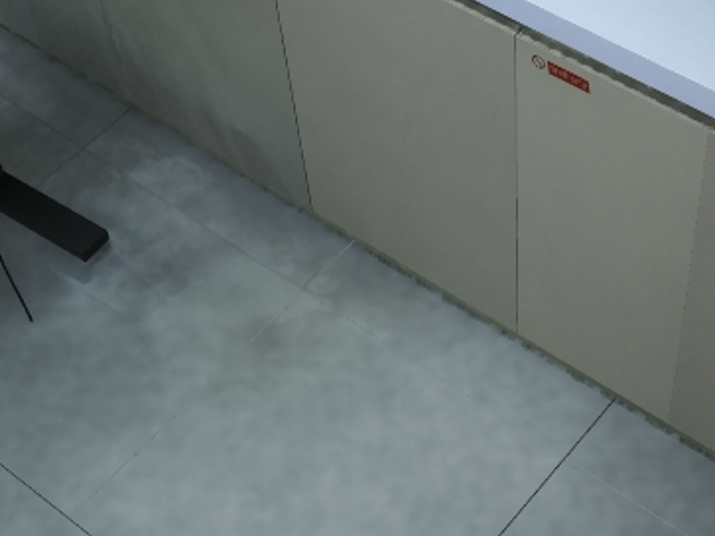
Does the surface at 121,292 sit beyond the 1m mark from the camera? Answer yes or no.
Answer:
Yes
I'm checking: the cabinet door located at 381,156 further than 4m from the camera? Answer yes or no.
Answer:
No
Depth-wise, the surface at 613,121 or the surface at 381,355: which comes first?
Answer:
The surface at 613,121
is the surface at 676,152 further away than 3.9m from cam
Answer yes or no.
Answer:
No
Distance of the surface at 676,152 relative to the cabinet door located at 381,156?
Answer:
~0.65m
